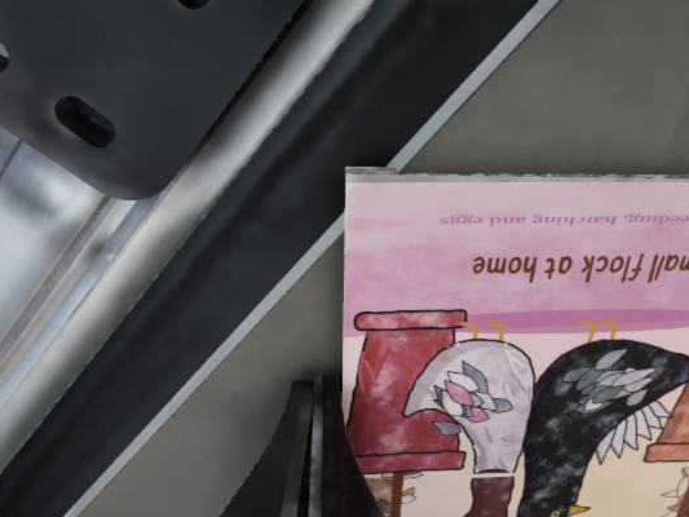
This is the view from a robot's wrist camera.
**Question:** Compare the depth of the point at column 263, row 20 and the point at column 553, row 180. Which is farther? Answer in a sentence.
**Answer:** Between the point at column 263, row 20 and the point at column 553, row 180, the greater distance from the camera belongs to the point at column 553, row 180.

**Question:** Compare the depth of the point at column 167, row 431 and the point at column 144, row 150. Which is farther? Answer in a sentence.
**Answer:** Between the point at column 167, row 431 and the point at column 144, row 150, the greater distance from the camera belongs to the point at column 167, row 431.

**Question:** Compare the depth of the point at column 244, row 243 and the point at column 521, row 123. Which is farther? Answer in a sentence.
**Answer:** Between the point at column 244, row 243 and the point at column 521, row 123, the greater distance from the camera belongs to the point at column 244, row 243.

